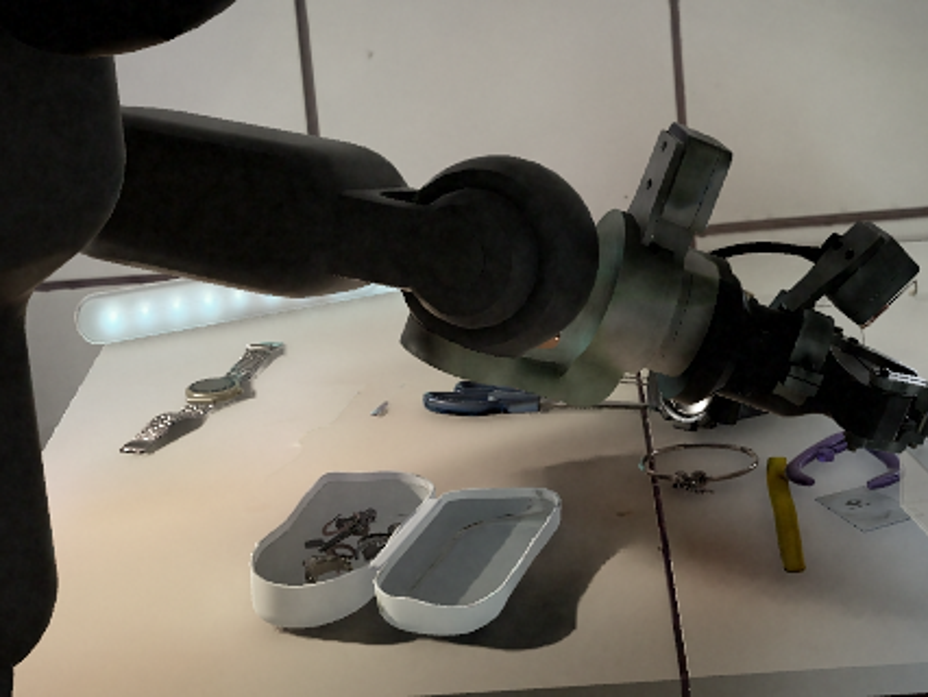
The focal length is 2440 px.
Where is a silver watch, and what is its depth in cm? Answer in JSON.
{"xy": [221, 386], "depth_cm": 152.4}
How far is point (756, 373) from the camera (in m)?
1.170
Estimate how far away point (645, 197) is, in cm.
116.2
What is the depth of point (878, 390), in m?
1.165
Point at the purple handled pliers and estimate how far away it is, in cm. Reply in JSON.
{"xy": [837, 445], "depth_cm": 135.2}
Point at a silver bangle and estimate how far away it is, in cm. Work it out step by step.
Position in the image: (680, 478)
Edge pixels: (640, 468), (755, 468)
Size in pixels = 755 - 640 = 115 px
Physical size ≈ 6.3 cm
Depth = focal length * physical size / size in pixels = 2440 * 6.3 / 115 = 133.7 cm
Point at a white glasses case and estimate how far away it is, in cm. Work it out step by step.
Position in the image: (458, 580)
Edge pixels: (257, 544), (533, 559)
Size in pixels = sqrt((533 - 257)^2 + (559 - 544)^2) = 276 px
Physical size ≈ 13.7 cm
Depth = focal length * physical size / size in pixels = 2440 * 13.7 / 276 = 121.1 cm
